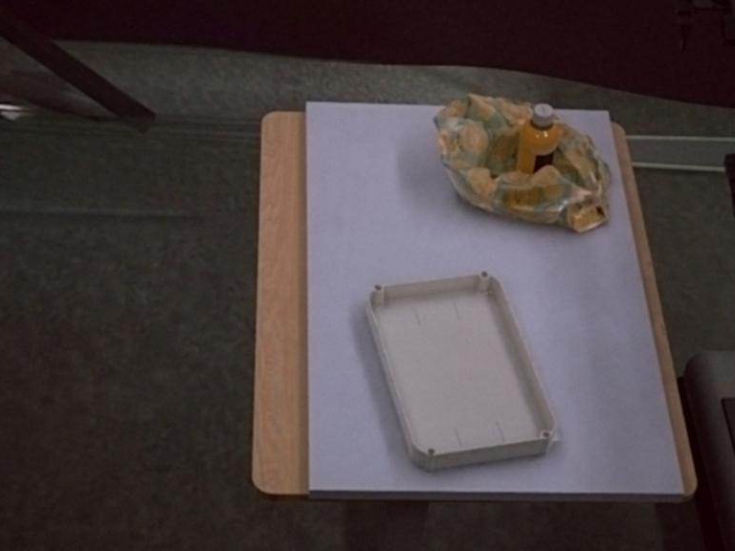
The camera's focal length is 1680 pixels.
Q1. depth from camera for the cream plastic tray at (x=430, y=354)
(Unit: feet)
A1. 7.8 feet.

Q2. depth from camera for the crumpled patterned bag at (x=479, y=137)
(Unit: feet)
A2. 8.6 feet.

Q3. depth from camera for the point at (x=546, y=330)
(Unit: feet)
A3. 8.0 feet.

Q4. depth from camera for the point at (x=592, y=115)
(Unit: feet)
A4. 9.1 feet.

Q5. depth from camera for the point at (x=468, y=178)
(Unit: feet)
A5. 8.4 feet.

